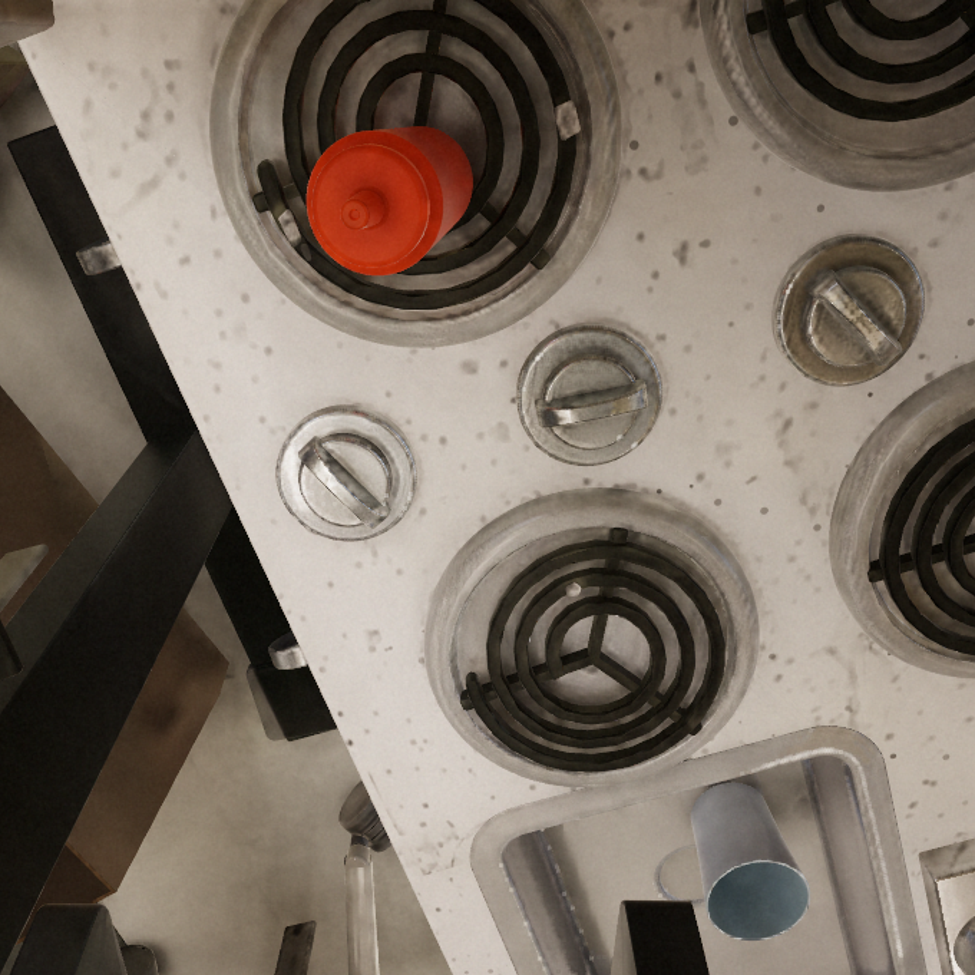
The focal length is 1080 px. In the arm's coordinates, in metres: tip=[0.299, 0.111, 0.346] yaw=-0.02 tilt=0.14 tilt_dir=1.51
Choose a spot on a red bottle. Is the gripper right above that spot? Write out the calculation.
Red bottle: pixel (353, 212)
Where the gripper would land: (431, 332)
Gap right in the image ≈ -0.015 m
Gap up in the image ≈ 0.055 m
Image right, in the arm's axes = (cos(yaw), sin(yaw)) = (cos(-0.02), sin(-0.02)) = (1.000, -0.020)
Image up, in the arm's axes = (-sin(yaw), cos(yaw)) = (0.020, 1.000)
Move = gap right × image right + gap up × image up = -0.015 × (1.000, -0.020) + 0.055 × (0.020, 1.000) = (-0.014, 0.055) m
New position = tip + move = (0.299, 0.111) + (-0.014, 0.055) = (0.285, 0.166) m
Distance to move = √((-0.014)² + 0.055²) = 0.057 m
Lined up (within 0.02 m)? 0.057 ≥ 0.02, so no
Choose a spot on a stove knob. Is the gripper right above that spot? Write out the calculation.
Stove knob: pixel (363, 491)
Where the gripper would land: (431, 332)
Gap right in the image ≈ -0.026 m
Gap up in the image ≈ -0.059 m
Image right, in the arm's axes = (cos(yaw), sin(yaw)) = (cos(-0.02), sin(-0.02)) = (1.000, -0.020)
Image up, in the arm's axes = (-sin(yaw), cos(yaw)) = (0.020, 1.000)
Move = gap right × image right + gap up × image up = -0.026 × (1.000, -0.020) + (-0.059) × (0.020, 1.000) = (-0.027, -0.058) m
New position = tip + move = (0.299, 0.111) + (-0.027, -0.058) = (0.272, 0.053) m
Distance to move = √((-0.027)² + (-0.058)²) = 0.064 m
Lined up (within 0.02 m)? 0.064 ≥ 0.02, so no
